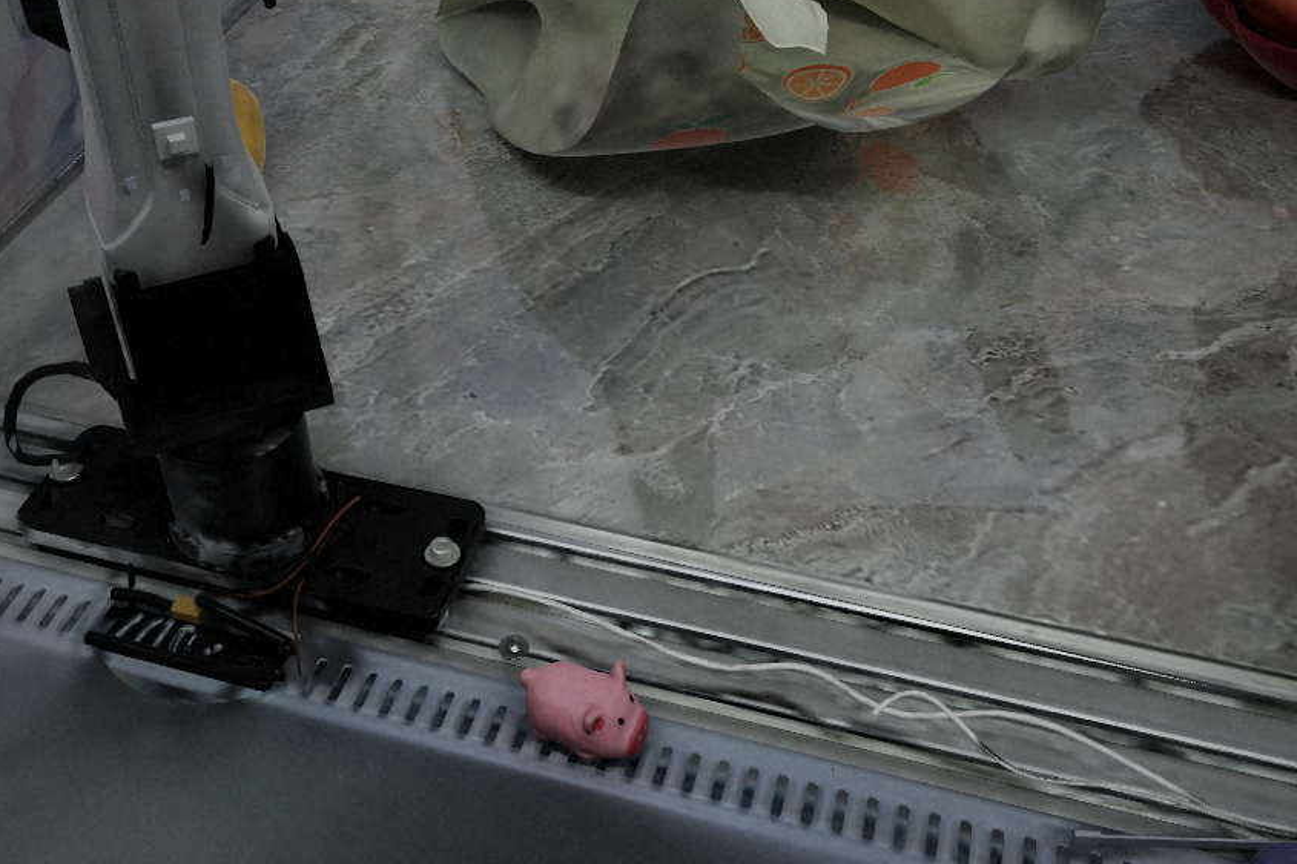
For a two-finger grasp, how wide is the pink pig toy near (567, 702)?
a. 4.3 cm
b. 2.2 cm
c. 8.3 cm
d. 16.2 cm
a

